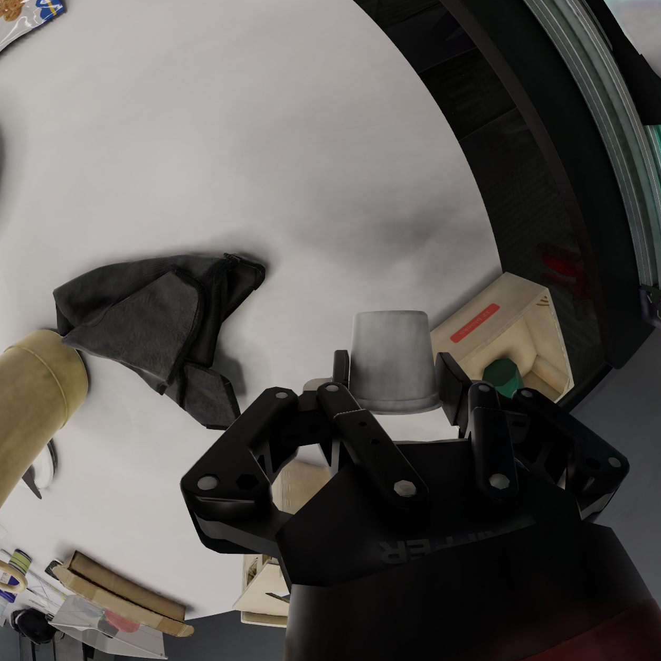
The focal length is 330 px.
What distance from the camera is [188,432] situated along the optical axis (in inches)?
11.89

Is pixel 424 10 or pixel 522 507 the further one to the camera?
pixel 424 10

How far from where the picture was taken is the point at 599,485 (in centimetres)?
6.7

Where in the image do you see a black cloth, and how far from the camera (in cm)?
(153, 299), 21.5 cm

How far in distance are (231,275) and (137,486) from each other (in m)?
0.300

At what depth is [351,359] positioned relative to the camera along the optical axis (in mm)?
155

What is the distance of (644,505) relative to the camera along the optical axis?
0.732 metres

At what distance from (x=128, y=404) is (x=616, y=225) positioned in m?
0.472

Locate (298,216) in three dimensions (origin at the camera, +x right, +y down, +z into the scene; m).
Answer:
(-0.025, -0.089, 0.243)

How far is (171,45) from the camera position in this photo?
17.2 centimetres

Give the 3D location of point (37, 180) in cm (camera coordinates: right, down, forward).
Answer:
(-27.2, -13.8, 19.1)

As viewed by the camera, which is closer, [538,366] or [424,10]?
[538,366]

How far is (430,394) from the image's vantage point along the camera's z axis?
14.1 cm

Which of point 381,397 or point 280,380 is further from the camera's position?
point 280,380

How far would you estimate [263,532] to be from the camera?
68mm

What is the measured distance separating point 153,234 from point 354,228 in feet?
0.543

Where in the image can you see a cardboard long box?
(127,593)

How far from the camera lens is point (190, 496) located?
0.068 meters

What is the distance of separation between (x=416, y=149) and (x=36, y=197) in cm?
34.7

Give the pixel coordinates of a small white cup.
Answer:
(407, 366)
